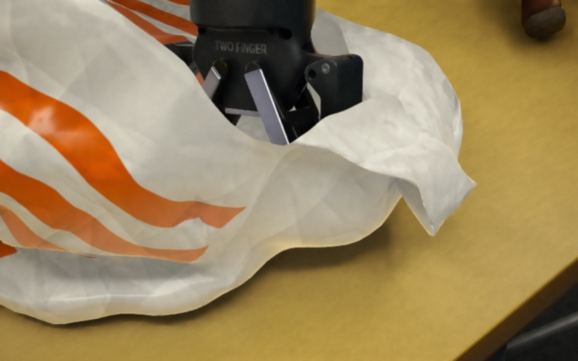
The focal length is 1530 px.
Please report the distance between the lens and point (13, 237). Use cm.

Roughly 84.1 cm

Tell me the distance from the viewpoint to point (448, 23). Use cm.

Roughly 111.0 cm

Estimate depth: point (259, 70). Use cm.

Roughly 88.5 cm

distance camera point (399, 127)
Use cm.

Roughly 87.6 cm

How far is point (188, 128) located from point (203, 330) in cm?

Roughly 17.3 cm

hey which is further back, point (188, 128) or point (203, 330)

Point (203, 330)

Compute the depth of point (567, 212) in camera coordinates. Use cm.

Roughly 98.0 cm

